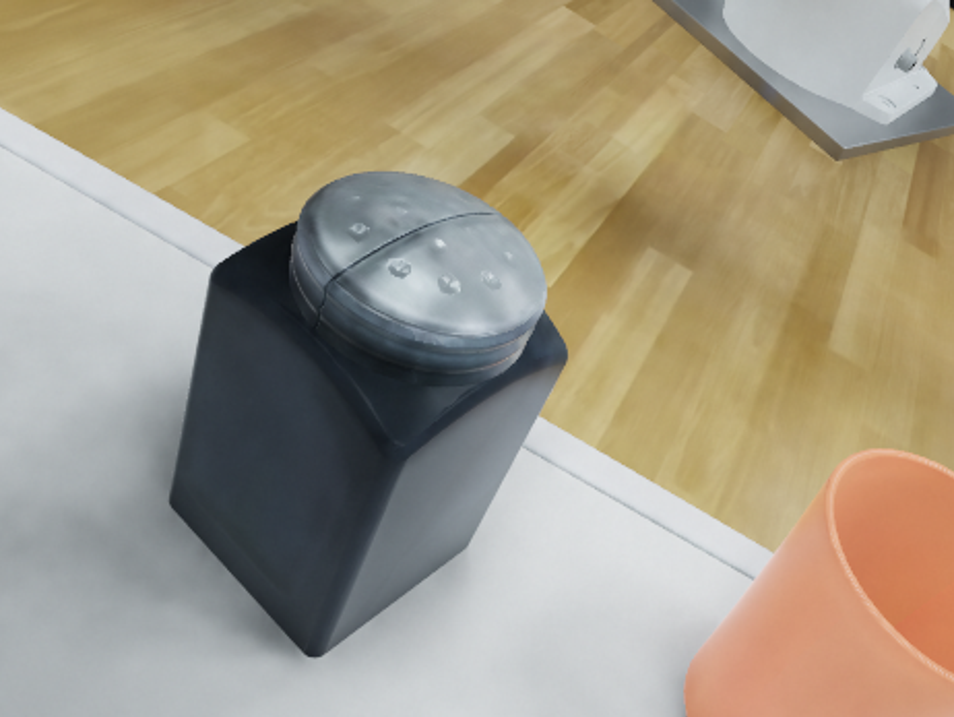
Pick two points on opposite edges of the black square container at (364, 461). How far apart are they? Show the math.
Physical size ≈ 4.7 cm
Endpoints: (186, 397), (488, 506)
Size in the image = √((488 - 186)² + (506 - 397)²) = 321 px
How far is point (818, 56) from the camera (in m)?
0.67
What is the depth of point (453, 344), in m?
0.10
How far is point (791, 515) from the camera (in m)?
0.38
